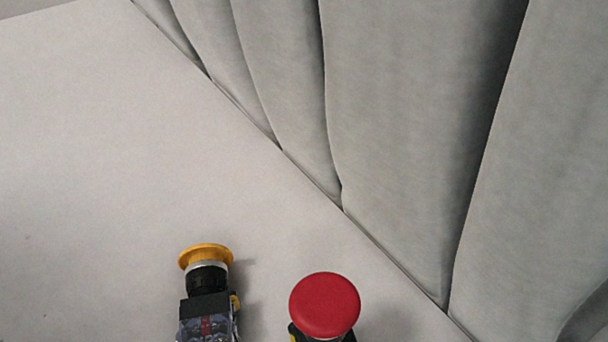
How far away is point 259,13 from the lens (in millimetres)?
272

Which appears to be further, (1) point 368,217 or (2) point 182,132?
(2) point 182,132

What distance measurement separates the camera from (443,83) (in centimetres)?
18.0

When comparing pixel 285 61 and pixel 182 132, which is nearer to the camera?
pixel 285 61

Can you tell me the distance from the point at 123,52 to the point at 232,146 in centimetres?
23.3

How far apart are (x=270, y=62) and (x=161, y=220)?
0.536 feet

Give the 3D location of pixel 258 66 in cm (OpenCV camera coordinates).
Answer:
(-3.1, -7.1, 31.0)

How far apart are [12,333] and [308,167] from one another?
238 millimetres

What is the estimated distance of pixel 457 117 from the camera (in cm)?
19.0

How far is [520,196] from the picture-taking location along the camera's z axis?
14.1 cm

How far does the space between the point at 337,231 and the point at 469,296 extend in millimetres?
146

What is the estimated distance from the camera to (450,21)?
162mm

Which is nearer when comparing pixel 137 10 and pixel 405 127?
pixel 405 127

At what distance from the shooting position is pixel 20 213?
381 mm

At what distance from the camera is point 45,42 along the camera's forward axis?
0.588m

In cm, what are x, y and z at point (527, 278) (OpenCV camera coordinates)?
(8.5, 4.1, 16.4)

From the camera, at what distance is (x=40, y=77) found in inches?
20.86

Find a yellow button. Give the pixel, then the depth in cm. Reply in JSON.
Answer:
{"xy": [199, 327], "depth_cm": 27.1}
